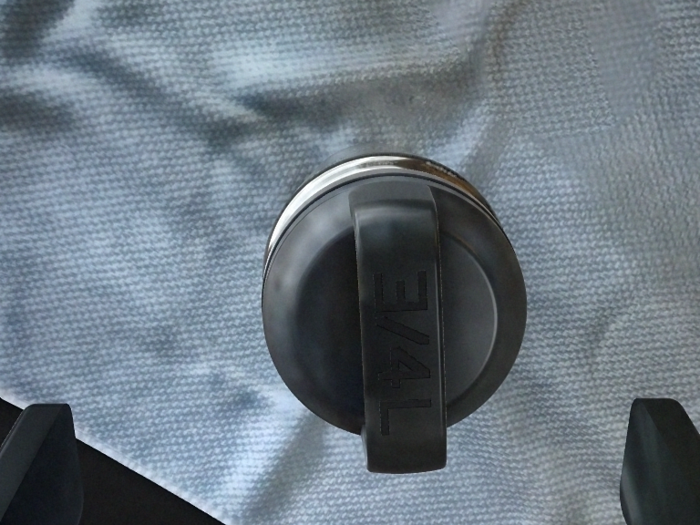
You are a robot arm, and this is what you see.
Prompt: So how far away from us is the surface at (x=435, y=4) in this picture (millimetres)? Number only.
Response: 454

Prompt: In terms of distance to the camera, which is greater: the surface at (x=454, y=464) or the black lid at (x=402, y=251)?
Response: surface at (x=454, y=464)

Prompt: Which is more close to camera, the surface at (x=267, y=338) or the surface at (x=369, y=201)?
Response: surface at (x=369, y=201)

